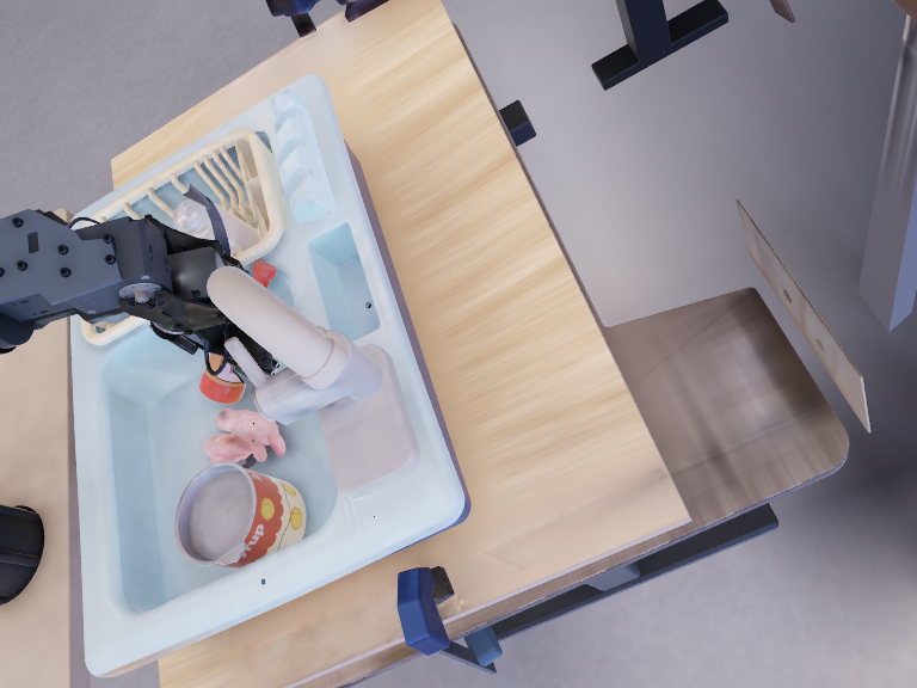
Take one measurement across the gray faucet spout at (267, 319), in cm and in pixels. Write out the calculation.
True size ≈ 7.3 cm
Edges: (210, 276), (340, 374)
Size in the image = √((340 − 210)² + (374 − 276)²) = 163 px
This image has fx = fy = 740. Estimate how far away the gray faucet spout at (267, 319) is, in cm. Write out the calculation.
Depth = focal length × true size / size in the image = 740 × 7.3 / 163 = 33.1 cm
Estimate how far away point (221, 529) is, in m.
0.48
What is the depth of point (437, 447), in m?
0.43
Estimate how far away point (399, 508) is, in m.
0.42
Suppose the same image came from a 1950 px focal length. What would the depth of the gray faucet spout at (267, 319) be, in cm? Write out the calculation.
Depth = focal length × true size / size in the image = 1950 × 7.3 / 163 = 87.3 cm
